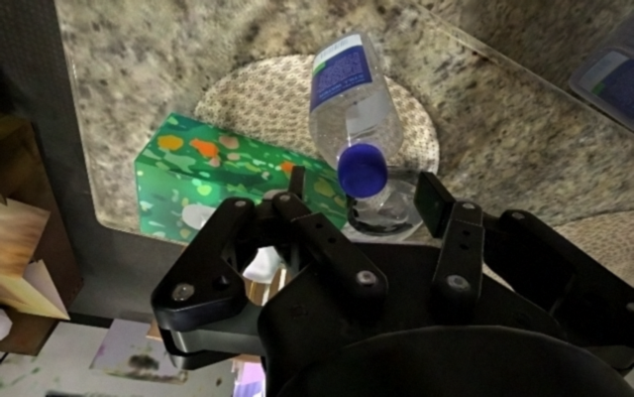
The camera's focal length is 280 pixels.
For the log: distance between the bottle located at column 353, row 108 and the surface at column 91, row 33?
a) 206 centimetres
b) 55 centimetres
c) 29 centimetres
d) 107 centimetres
c
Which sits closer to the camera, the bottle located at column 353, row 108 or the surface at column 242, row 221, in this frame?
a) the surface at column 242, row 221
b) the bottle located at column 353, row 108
a
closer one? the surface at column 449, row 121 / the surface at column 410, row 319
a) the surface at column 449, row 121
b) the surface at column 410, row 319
b
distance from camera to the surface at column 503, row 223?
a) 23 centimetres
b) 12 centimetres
b
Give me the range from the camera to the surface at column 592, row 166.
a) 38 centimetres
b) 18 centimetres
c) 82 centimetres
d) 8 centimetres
a
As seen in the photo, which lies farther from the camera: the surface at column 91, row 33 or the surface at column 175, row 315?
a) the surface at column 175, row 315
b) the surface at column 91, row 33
b
